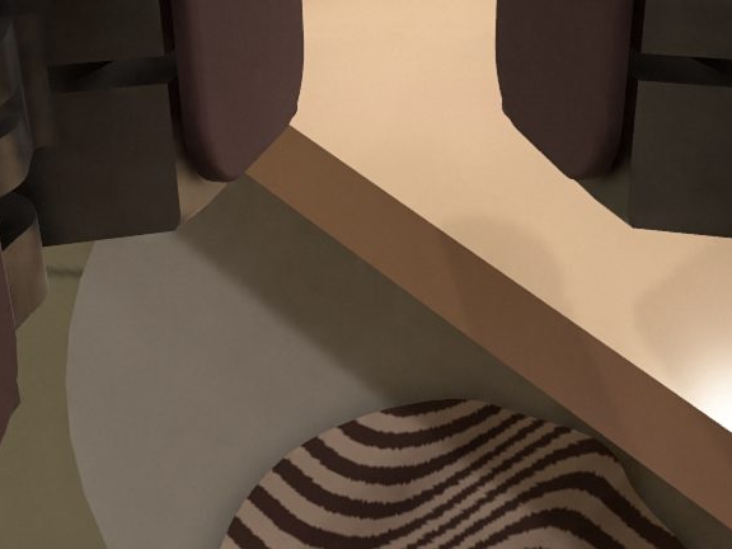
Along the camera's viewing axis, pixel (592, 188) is 12 centimetres out.
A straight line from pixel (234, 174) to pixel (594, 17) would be 4 centimetres long.
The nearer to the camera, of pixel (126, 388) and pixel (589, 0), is pixel (589, 0).
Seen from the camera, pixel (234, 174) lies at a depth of 12 centimetres.
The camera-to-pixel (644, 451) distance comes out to 19 centimetres.
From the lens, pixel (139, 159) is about 11 centimetres away.
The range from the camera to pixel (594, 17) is 11 centimetres.
